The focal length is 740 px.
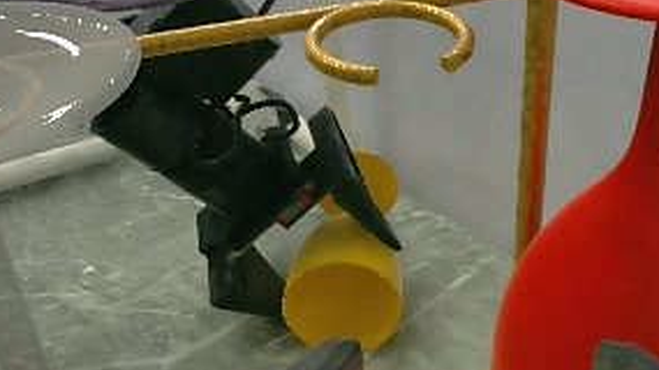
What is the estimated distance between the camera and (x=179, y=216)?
0.723m

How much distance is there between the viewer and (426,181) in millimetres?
694

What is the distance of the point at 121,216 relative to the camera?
733 millimetres

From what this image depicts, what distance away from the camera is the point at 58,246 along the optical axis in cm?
70.1

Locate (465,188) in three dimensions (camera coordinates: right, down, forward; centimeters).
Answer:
(12.1, 0.3, 64.1)

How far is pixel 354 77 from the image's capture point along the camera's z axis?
13.9 cm

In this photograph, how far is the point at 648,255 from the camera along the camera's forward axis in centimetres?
18.2

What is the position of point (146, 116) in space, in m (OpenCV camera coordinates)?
(-0.107, -0.042, 0.474)

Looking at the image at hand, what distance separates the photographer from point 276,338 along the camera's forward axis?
565 millimetres

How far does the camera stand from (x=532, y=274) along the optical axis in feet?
0.679
